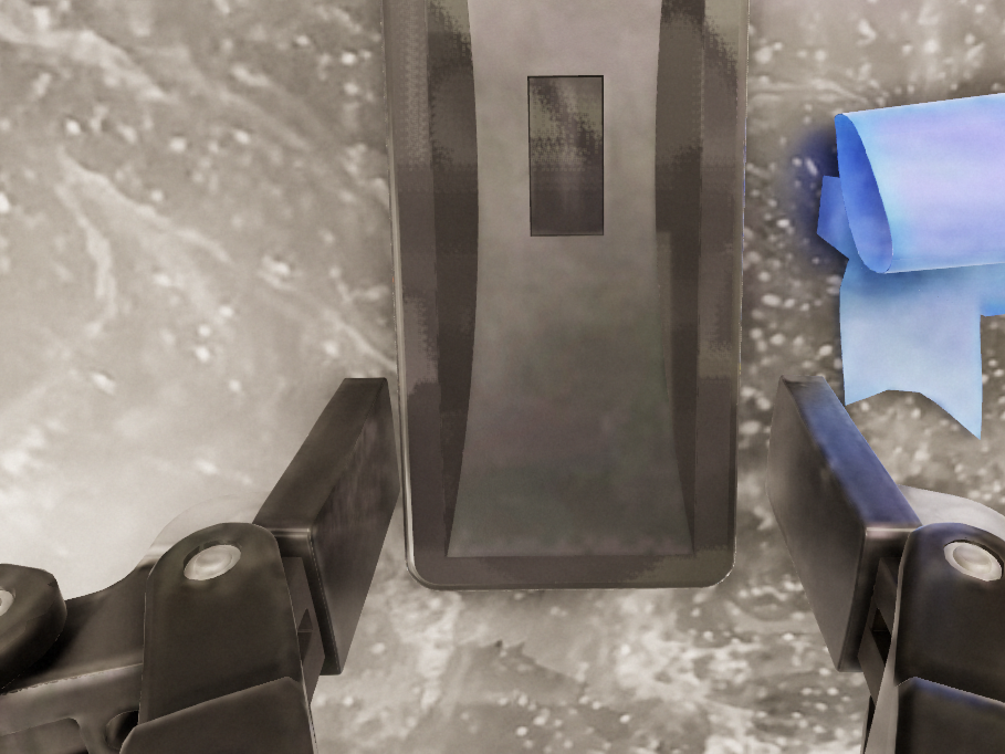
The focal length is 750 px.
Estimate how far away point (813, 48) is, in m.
0.12
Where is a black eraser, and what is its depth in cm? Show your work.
Pixel: (576, 317)
Edges: (391, 248), (742, 248)
Span in pixels = 742 - 391 = 351 px
Actual span ≈ 4.7 cm
Distance = focal length * actual span / span in pixels = 750 * 4.7 / 351 = 10.0 cm
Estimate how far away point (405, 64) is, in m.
0.10
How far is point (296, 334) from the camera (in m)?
0.13
